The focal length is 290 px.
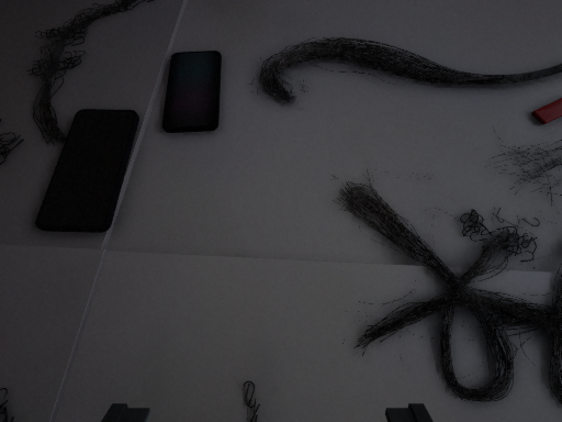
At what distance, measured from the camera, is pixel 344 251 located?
0.314m

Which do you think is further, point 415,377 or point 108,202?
point 108,202

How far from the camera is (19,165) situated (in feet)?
1.156

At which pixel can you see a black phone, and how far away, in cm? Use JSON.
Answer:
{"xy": [89, 177], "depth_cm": 33.3}

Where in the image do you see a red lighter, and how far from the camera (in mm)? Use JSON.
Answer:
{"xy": [548, 117], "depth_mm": 368}

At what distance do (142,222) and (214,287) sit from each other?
117mm

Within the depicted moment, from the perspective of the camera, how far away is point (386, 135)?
36.9 centimetres

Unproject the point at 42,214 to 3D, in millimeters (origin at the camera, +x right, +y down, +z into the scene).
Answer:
(-257, 4, 316)

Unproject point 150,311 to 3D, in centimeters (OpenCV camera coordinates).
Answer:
(-12.5, 9.6, 28.2)

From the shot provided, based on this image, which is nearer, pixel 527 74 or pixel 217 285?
pixel 217 285

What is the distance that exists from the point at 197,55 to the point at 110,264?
0.303 meters

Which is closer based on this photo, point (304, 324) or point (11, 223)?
point (304, 324)

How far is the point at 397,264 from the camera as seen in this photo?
307 millimetres

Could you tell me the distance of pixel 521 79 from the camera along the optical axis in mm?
390

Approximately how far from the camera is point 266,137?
371 millimetres

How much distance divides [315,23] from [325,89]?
132 millimetres

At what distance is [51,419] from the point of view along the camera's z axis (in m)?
0.246

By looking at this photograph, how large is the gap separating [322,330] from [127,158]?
28.9 cm

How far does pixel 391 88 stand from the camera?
1.306 feet
